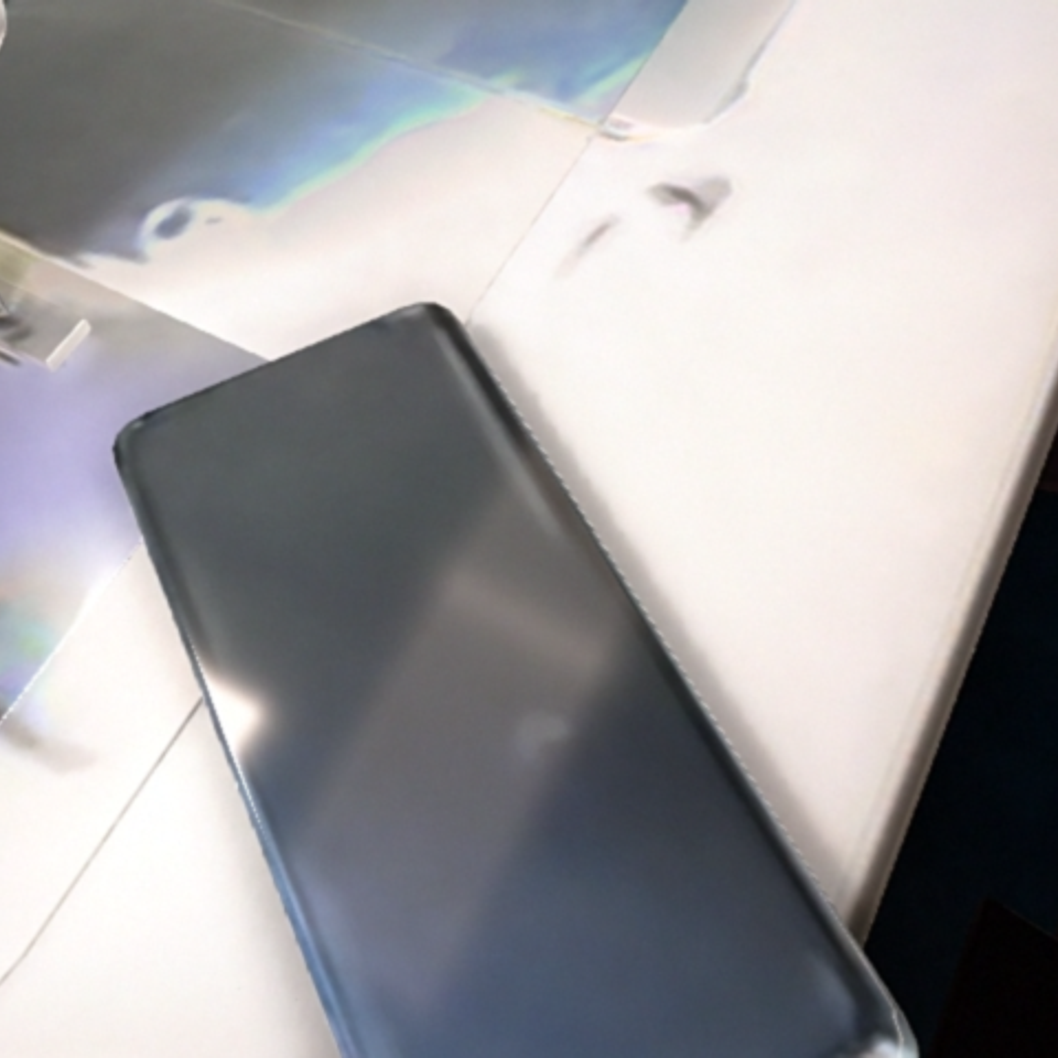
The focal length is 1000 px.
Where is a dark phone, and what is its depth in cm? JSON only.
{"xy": [591, 865], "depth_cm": 15.3}
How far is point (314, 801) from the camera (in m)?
0.160
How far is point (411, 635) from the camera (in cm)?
17.2
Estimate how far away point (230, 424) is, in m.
0.195
